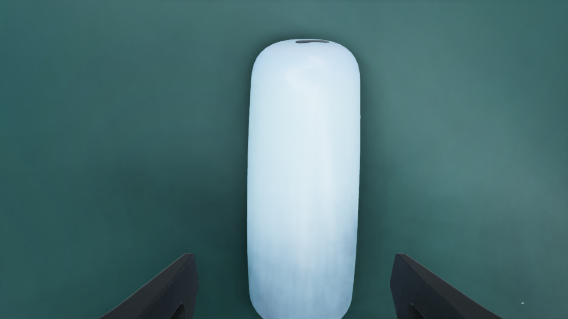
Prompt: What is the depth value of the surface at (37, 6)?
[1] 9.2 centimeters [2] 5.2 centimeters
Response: 1

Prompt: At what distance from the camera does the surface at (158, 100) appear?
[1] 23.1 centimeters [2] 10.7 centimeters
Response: 2

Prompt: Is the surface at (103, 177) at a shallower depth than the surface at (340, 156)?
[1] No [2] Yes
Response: 1

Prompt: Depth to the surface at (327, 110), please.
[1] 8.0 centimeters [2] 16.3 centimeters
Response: 1

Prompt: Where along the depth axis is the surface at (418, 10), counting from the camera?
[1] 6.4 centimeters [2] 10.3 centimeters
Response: 2

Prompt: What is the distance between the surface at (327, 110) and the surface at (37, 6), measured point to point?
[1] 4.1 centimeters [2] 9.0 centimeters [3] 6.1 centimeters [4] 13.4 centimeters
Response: 2

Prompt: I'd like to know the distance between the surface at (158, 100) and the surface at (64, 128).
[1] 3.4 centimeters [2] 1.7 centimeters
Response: 1

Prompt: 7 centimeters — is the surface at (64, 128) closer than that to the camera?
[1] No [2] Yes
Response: 1

